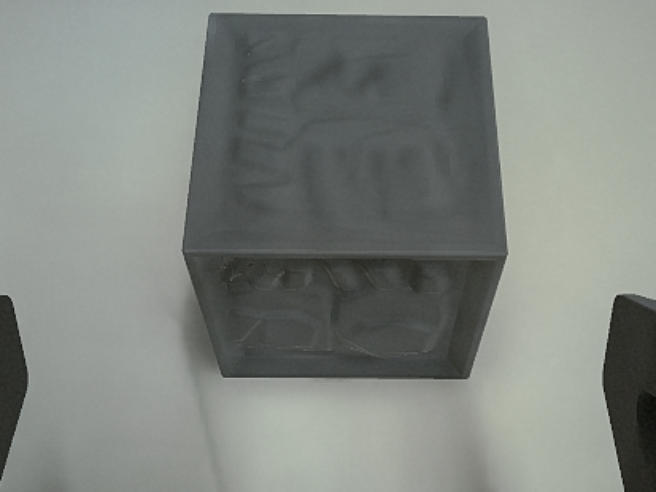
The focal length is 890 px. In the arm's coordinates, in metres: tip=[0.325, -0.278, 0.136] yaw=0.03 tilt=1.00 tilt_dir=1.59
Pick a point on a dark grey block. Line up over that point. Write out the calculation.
Dark grey block: pixel (399, 130)
Where the gripper would land: (325, 480)
Error right in the picture ~ 0.013 m
Error up in the picture ~ 0.048 m
Picture right, in the arm's axes = (cos(yaw), sin(yaw)) = (cos(0.03), sin(0.03)) = (1.000, 0.030)
Picture up, in the arm's axes = (-sin(yaw), cos(yaw)) = (-0.030, 1.000)
Move = error right * picture right + error up * picture up = 0.013 * (1.000, 0.030) + 0.048 * (-0.030, 1.000) = (0.012, 0.048) m
Goal = tip + move = (0.325, -0.278) + (0.012, 0.048) = (0.337, -0.230) m
Distance to move = sqrt(0.012**2 + 0.048**2) = 0.049 m
Lined up before the move (within 0.02 m)? 0.049 >= 0.02, so no
